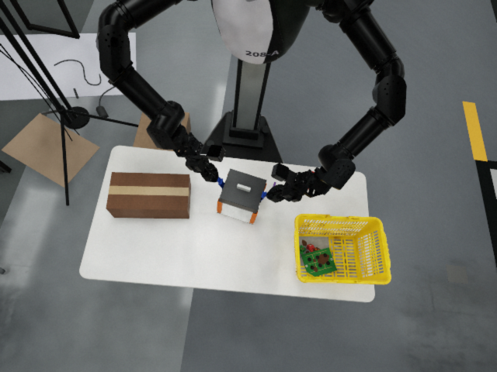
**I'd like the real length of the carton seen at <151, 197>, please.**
0.32 meters

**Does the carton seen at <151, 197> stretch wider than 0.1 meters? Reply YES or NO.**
YES

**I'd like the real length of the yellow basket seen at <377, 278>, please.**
0.37 meters

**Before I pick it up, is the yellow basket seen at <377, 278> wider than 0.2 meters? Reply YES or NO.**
YES

